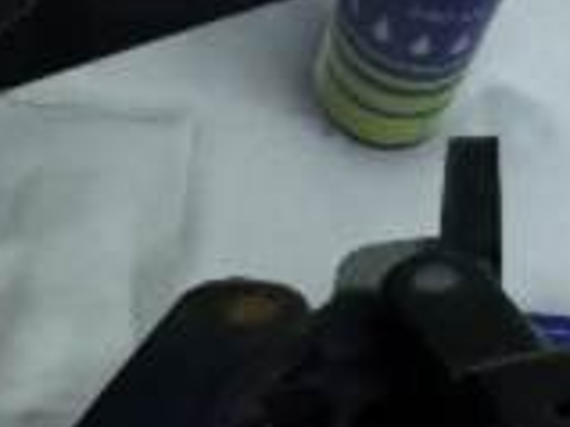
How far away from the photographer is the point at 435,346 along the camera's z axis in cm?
11.1

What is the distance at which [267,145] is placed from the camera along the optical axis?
1.407 ft

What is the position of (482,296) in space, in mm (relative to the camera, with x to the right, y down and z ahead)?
(20, 8, 119)

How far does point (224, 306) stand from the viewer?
12.2cm

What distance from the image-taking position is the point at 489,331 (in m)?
0.113

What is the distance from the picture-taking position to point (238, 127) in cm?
43.0

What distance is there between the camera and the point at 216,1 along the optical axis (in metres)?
1.330

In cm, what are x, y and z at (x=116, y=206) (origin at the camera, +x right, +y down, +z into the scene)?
(-5.3, -0.3, 40.0)

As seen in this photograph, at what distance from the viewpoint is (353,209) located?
422 millimetres

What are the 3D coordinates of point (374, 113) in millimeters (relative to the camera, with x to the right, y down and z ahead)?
(31, -34, 410)

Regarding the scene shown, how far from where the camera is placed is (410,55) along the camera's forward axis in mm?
376

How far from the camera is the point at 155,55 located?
0.439 meters
